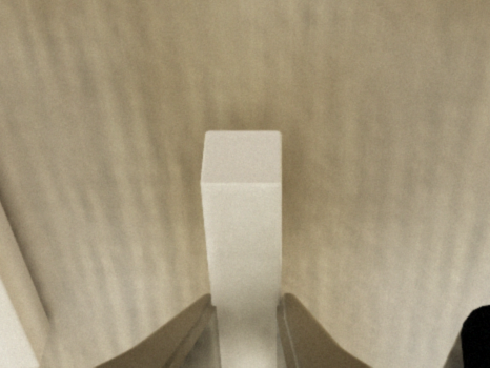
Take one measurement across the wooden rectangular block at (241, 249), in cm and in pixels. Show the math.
Real size ≈ 1.0 cm
Edges: (206, 249), (281, 249)
Apparent size = 281 - 206 = 75 px
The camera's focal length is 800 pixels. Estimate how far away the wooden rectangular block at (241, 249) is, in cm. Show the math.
Distance = focal length * real size / apparent size = 800 * 1.0 / 75 = 10.7 cm
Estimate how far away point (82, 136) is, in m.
0.13
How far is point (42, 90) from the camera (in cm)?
12.3
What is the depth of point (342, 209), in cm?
14.2
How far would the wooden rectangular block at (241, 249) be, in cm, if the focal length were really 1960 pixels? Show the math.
Distance = focal length * real size / apparent size = 1960 * 1.0 / 75 = 26.1 cm
